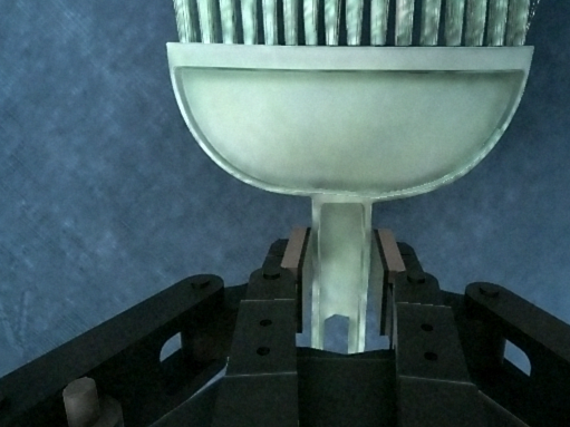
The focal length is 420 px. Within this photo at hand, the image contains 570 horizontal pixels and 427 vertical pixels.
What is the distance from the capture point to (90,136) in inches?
9.39

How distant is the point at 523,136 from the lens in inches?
8.33

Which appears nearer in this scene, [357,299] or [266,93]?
[266,93]

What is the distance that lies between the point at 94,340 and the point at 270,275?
1.67 inches

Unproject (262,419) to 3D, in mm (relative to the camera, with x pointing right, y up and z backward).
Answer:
(-3, -29, -61)

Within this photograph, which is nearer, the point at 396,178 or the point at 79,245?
the point at 396,178

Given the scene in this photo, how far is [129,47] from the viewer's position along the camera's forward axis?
0.724 feet

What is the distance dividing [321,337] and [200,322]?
0.076 metres

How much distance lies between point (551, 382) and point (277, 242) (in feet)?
0.306

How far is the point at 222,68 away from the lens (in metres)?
0.141

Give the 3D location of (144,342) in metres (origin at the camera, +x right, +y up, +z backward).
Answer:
(-0.029, -0.027, -0.094)

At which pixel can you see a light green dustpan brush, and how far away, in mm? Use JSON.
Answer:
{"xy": [299, 103], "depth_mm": 144}

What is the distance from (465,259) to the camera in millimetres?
237

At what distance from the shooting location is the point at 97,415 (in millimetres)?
83

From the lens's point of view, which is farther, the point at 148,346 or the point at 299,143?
the point at 299,143

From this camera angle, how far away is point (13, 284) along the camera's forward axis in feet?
0.897

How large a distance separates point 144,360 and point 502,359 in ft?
0.286

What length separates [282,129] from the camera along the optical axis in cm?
14.8
